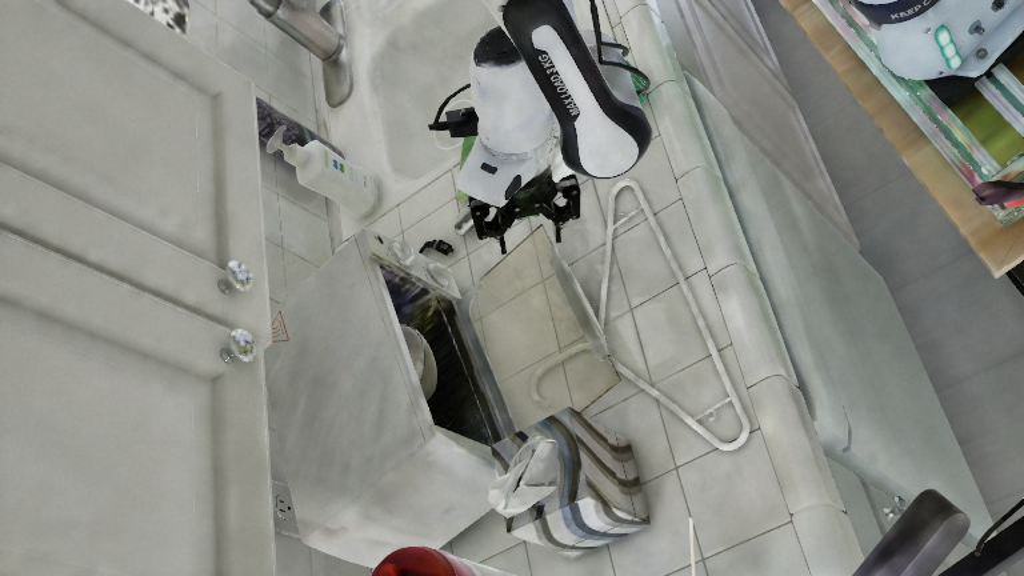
Okay, the striped tissue box versus the white soap bottle @ column 316, row 167: which one's closer to the camera? Reply in plain English.
In the depth comparison of the striped tissue box and the white soap bottle @ column 316, row 167, the closer one is the striped tissue box.
what's the real distance the striped tissue box @ column 594, row 450 to the white soap bottle @ column 316, row 167
Reply in plain English.
The distance separating the striped tissue box @ column 594, row 450 and the white soap bottle @ column 316, row 167 is roughly 0.7m.
Measured side to side, is the white soap bottle @ column 316, row 167 larger than 0.11m? (yes/no)
No
